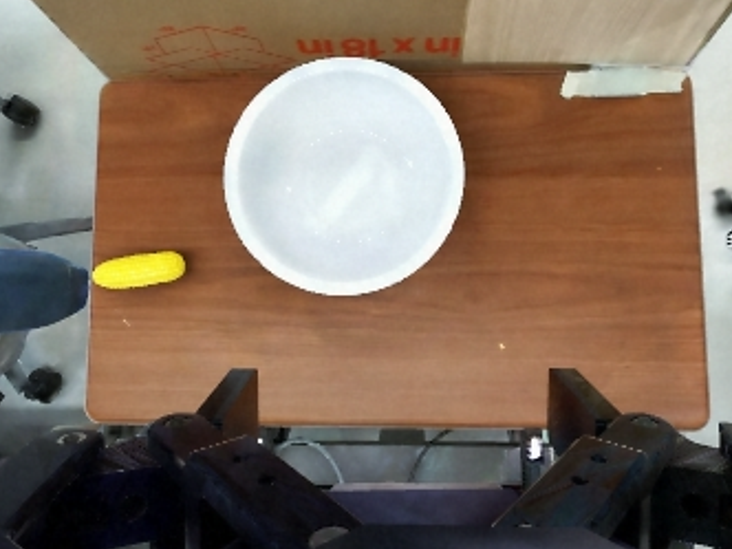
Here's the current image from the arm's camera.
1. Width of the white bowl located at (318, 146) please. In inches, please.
8.2 in
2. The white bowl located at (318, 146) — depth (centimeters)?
57.7 cm
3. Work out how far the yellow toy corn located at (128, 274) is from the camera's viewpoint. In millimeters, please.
551 mm
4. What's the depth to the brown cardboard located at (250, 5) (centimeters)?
50.6 cm
